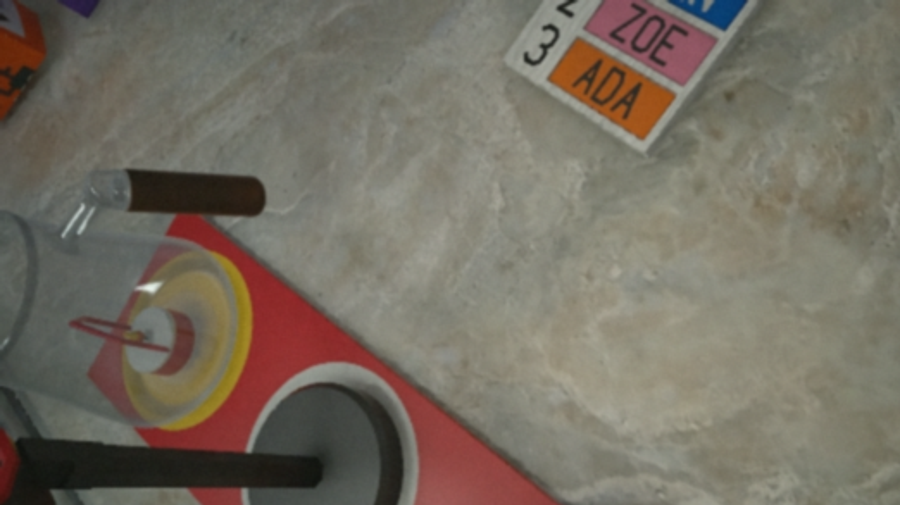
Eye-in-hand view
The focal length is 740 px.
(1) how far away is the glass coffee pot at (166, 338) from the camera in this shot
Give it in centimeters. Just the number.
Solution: 36.9
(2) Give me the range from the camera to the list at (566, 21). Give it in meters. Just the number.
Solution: 0.354
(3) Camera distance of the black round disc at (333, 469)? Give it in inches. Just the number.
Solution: 13.8
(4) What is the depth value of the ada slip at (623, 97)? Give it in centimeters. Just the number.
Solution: 33.4
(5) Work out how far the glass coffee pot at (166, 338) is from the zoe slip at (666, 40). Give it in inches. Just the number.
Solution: 11.0
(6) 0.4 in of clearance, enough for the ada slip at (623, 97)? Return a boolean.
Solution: false
